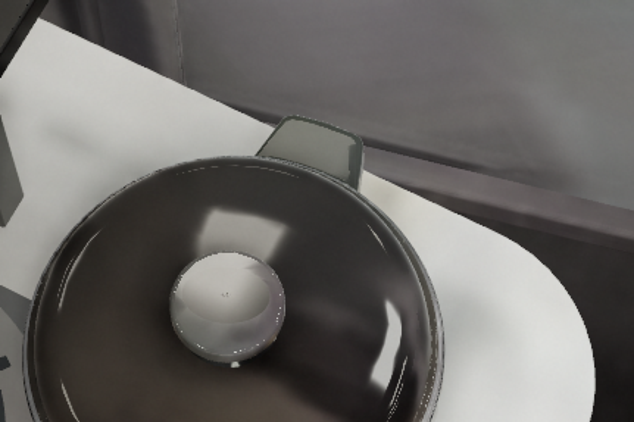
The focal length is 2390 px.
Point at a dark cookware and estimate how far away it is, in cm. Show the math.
Position in the image: (303, 322)
Opposite edges: (26, 348), (437, 348)
Size in pixels = 437 - 26 = 411 px
Real size ~ 11.9 cm
Distance = focal length * real size / size in pixels = 2390 * 11.9 / 411 = 69.2 cm
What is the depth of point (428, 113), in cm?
147.4
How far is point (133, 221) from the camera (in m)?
0.699
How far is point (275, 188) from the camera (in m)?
0.703
